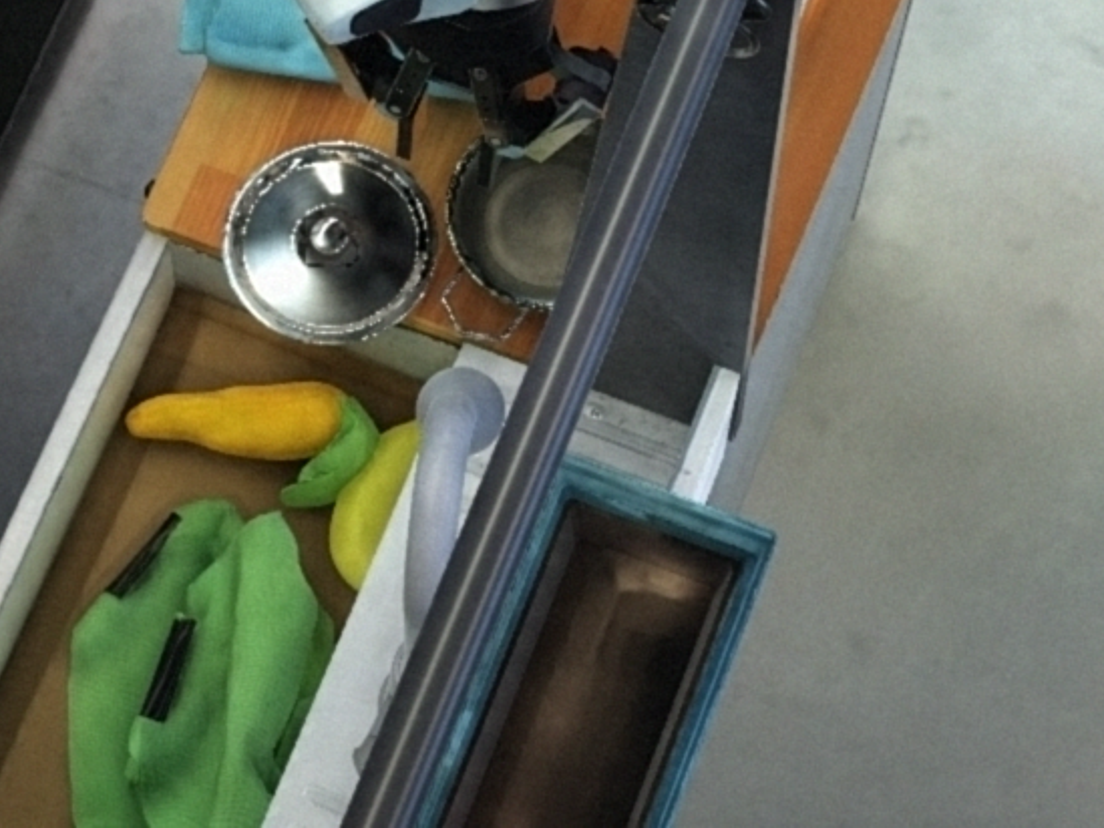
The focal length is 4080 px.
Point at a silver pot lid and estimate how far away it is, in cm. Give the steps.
Pixel: (334, 205)
Edges: (255, 169), (403, 317)
Size in pixels = sqrt((403 - 255)**2 + (317 - 169)**2) = 209 px
Actual size ~ 9.9 cm
Distance from the camera = focal length * actual size / size in pixels = 4080 * 9.9 / 209 = 193.3 cm
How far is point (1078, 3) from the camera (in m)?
2.568
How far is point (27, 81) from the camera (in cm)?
247.1
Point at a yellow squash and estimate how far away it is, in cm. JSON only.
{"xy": [344, 447], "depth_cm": 189.3}
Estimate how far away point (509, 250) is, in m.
1.878
